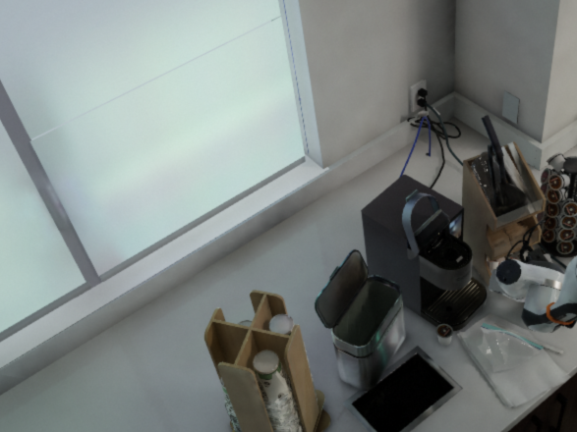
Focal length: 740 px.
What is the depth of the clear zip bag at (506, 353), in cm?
222.0
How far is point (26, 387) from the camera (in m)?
2.272
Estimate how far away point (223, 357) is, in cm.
188.0
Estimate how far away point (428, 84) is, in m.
2.747
